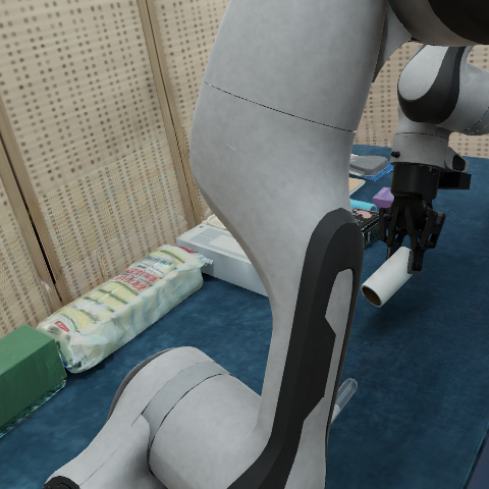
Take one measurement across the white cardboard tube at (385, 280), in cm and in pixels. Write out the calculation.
True span ~ 9.3 cm
Opposite edges: (367, 299), (408, 259)
Span in pixels = sqrt((408 - 367)**2 + (299 - 259)**2) = 57 px
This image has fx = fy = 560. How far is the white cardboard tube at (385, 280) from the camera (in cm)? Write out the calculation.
Distance from the camera = focal length * true span / span in pixels = 560 * 9.3 / 57 = 91.4 cm
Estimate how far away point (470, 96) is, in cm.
76.7
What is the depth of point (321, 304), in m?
0.348
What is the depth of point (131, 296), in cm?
99.0
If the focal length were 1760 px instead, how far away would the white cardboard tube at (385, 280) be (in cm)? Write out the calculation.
Distance from the camera = focal length * true span / span in pixels = 1760 * 9.3 / 57 = 287.2 cm
